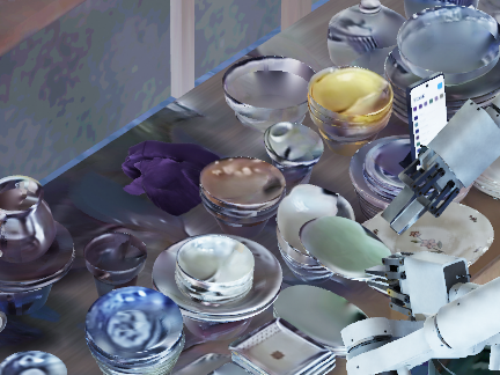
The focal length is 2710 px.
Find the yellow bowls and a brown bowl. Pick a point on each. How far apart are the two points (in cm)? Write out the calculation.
Yellow bowls: pixel (348, 100), depth ≈ 439.7 cm
Brown bowl: pixel (229, 188), depth ≈ 419.0 cm
Gap across the image ≈ 23.0 cm
Depth gap = 439.7 - 419.0 = 20.7 cm
Straight-line distance = √(gap across the image² + depth gap²) = √(23.0² + 20.7²) = 30.9 cm
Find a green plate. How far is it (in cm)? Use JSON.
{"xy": [329, 247], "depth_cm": 394.4}
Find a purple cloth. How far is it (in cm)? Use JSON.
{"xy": [156, 160], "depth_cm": 426.2}
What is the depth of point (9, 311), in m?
4.004
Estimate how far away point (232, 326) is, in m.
3.951
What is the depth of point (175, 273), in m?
3.985
